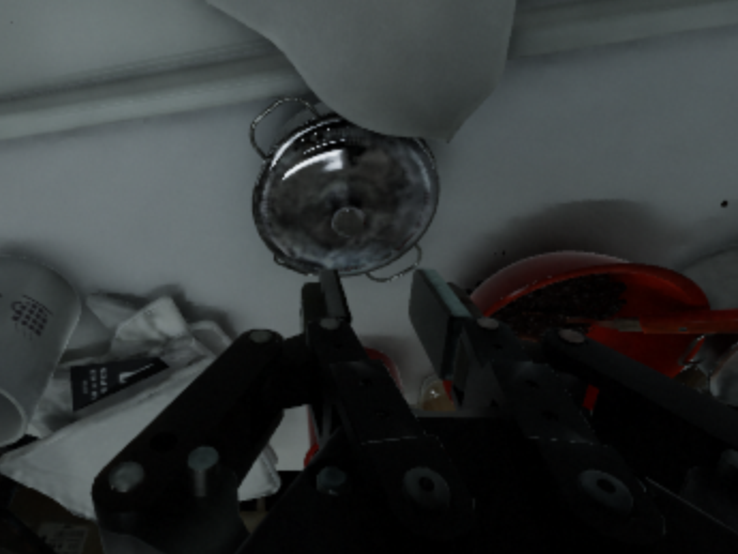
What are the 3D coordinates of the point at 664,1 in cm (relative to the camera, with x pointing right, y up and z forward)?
(12.5, 12.6, 23.1)

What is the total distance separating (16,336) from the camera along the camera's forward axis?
0.766 feet

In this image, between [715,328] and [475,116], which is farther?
[715,328]

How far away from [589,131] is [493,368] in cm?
23.8

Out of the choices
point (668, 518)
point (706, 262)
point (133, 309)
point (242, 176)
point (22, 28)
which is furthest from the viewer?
point (706, 262)

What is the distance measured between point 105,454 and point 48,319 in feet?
0.384

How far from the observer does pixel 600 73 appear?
0.274 meters

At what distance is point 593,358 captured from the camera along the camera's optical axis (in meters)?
0.124

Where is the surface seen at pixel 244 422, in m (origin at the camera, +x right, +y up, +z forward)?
(-0.030, -0.033, 0.102)

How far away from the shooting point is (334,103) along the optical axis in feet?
0.678

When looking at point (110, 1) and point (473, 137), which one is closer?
point (110, 1)

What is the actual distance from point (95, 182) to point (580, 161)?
0.300 metres

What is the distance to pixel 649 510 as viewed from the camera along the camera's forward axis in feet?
0.249

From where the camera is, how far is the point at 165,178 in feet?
0.843

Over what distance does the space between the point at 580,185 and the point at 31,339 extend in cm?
35.8

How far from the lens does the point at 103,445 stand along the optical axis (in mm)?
305

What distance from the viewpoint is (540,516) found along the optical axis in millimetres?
82

